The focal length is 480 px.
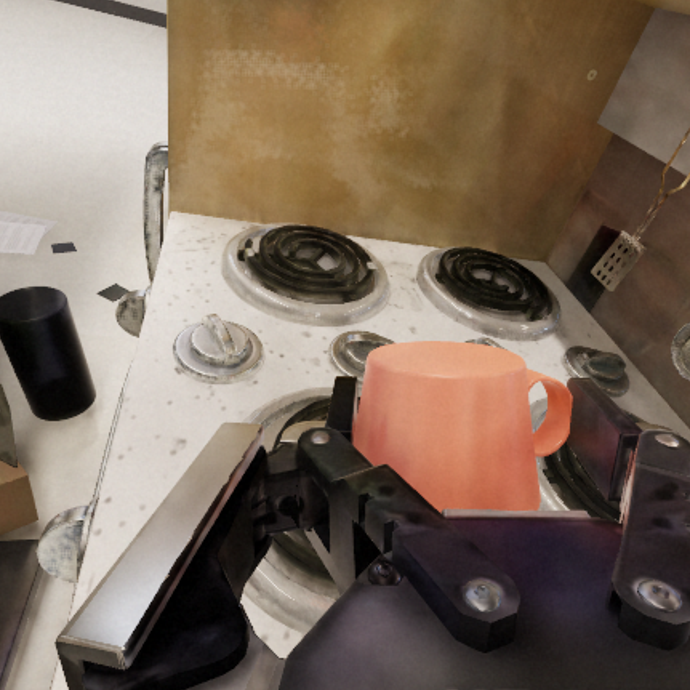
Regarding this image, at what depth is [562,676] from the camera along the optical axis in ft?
0.21

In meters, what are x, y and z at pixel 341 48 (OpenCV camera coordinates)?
(-0.001, -0.222, 0.360)

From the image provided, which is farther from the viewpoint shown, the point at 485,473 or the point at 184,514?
the point at 485,473

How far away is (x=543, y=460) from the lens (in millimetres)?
282

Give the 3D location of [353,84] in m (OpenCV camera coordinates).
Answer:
(0.008, -0.205, 0.377)

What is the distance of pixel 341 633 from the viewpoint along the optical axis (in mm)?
70

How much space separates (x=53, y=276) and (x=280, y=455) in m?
1.29

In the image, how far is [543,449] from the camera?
15.4 cm

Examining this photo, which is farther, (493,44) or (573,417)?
(493,44)

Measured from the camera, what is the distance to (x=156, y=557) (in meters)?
0.08

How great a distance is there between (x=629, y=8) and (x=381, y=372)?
1.385 ft

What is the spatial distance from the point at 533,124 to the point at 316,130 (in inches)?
7.59

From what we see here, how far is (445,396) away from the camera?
0.12m

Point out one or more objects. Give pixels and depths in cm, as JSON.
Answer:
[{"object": "stove knob", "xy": [220, 348], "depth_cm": 28.8}, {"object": "hanging spatula", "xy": [628, 242], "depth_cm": 34.3}]

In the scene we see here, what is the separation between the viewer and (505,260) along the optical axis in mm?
460

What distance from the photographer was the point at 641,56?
14.93 inches

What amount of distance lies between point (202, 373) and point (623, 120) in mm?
394
